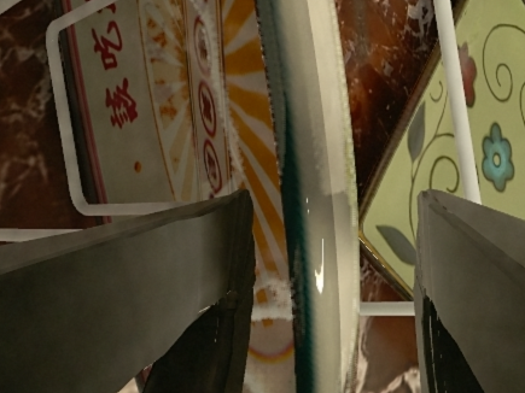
Distance from the end of the fingers to the point at (473, 4), please. ~32.5 cm.
What forward distance along the approach axis separates the fingertips from the point at (114, 148)? ~13.1 cm.
Lateral offset, tool tip to the point at (114, 148)? 7.7 cm left.
